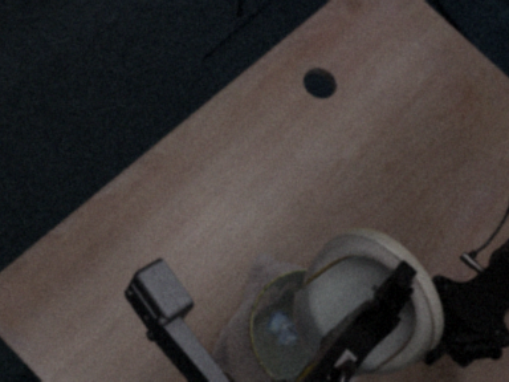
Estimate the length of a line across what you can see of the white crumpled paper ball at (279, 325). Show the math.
Actual size: about 4.5 cm
Endpoints: (271, 315), (295, 344)
Apparent size = sqrt((295 - 271)^2 + (344 - 315)^2) = 38 px
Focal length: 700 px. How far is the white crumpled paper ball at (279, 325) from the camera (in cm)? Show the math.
Depth = focal length * actual size / apparent size = 700 * 4.5 / 38 = 82.9 cm
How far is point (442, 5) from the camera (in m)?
1.883
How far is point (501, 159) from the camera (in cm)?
104.4
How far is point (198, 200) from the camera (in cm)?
91.4
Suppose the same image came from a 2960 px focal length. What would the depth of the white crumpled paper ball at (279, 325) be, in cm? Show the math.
Depth = focal length * actual size / apparent size = 2960 * 4.5 / 38 = 350.5 cm
